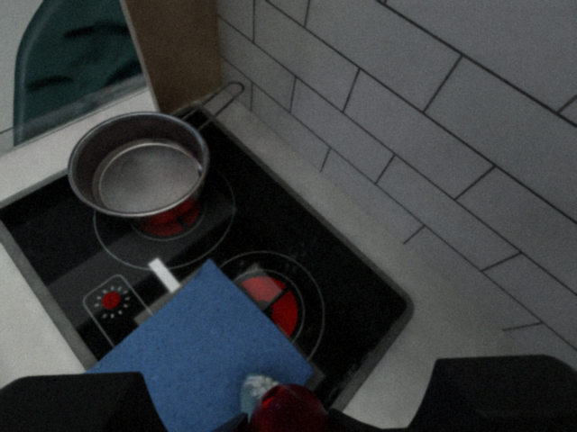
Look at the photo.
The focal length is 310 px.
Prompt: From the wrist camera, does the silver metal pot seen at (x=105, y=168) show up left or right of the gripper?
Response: Measured against the claw, the silver metal pot seen at (x=105, y=168) lies left.

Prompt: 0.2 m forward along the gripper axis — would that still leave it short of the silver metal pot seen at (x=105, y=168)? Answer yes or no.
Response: no

